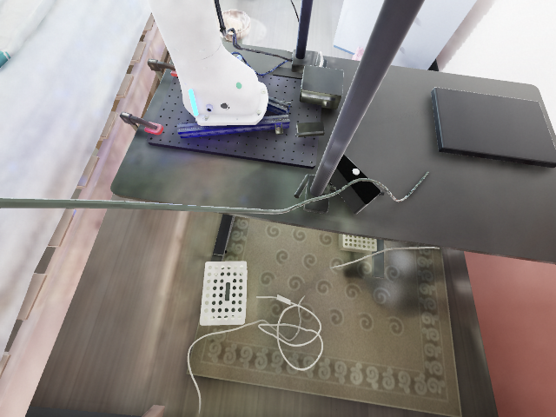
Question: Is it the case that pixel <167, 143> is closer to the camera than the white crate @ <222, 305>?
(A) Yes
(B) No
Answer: A

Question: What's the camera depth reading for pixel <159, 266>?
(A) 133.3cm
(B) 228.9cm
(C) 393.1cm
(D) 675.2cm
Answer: A

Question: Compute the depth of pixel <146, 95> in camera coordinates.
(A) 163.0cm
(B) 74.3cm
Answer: B

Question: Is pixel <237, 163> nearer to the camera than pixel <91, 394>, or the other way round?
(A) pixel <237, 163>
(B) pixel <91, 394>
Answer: A

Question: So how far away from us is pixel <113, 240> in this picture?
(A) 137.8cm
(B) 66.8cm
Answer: A

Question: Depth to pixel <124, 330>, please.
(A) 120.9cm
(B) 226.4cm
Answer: A

